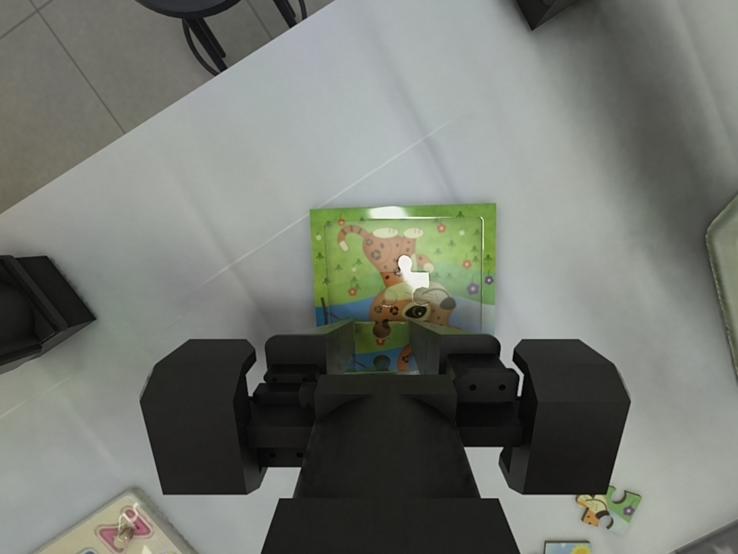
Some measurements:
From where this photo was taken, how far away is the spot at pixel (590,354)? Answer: I'd estimate 0.104m.
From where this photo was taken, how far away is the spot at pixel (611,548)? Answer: I'd estimate 0.249m.
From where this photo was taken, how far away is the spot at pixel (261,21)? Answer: I'd estimate 0.817m.
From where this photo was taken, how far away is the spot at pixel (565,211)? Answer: I'd estimate 0.196m.
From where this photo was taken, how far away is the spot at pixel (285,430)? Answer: I'd estimate 0.109m.
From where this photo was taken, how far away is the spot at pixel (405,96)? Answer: I'd estimate 0.184m.
